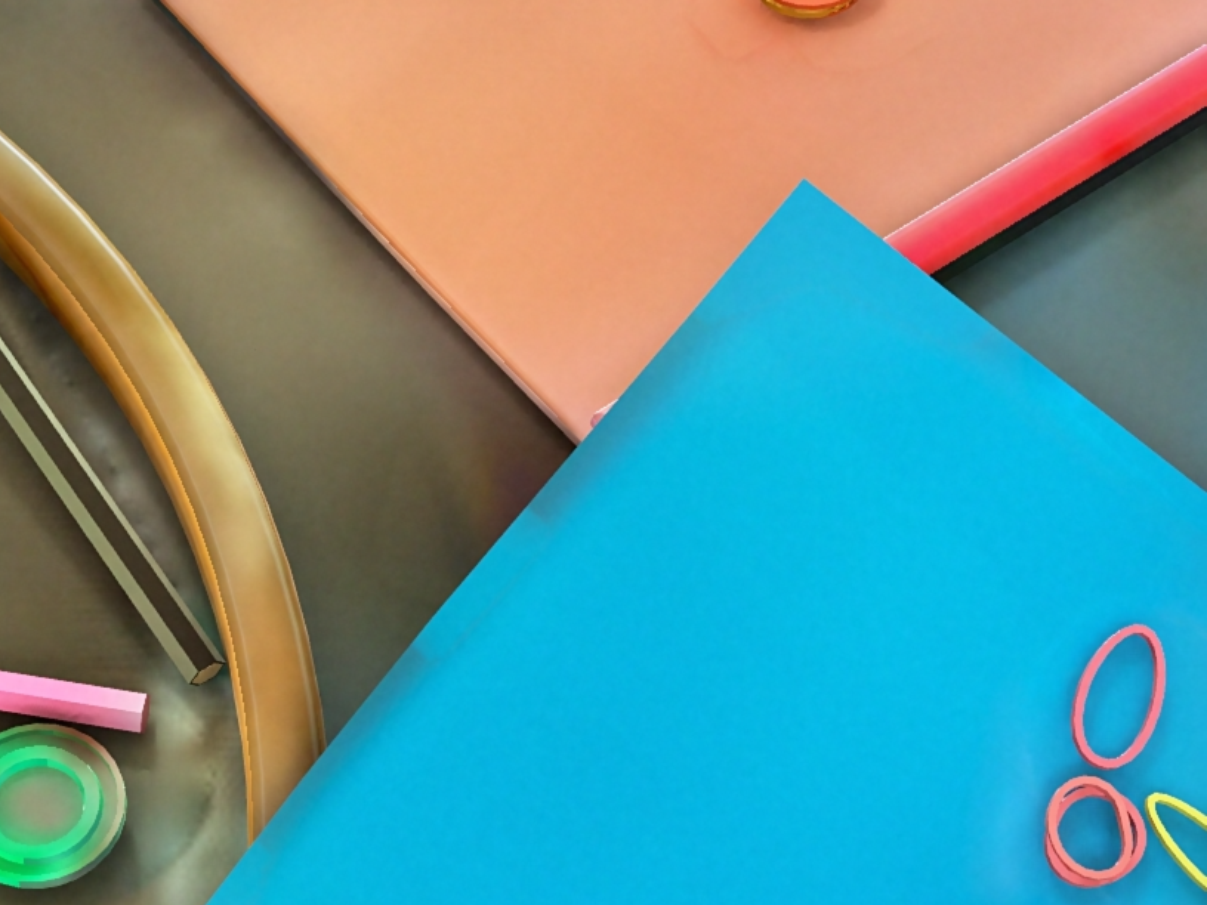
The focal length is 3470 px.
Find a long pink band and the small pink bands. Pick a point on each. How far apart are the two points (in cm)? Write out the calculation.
Long pink band: at (1079, 697), depth: about 61.3 cm
Small pink bands: at (1064, 864), depth: about 60.3 cm
Difference across the image: about 2.9 cm
Depth difference = 61.3 - 60.3 = 1.0 cm
Distance = sqrt(difference across the image^2 + depth difference^2) = sqrt(2.9^2 + 1.0^2) = 3.1 cm
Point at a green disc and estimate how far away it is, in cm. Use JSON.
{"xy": [56, 784], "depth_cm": 60.6}
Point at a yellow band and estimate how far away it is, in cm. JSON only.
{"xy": [1164, 799], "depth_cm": 61.0}
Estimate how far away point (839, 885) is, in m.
0.597
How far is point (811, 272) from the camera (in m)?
0.624
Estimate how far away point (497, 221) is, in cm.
69.2
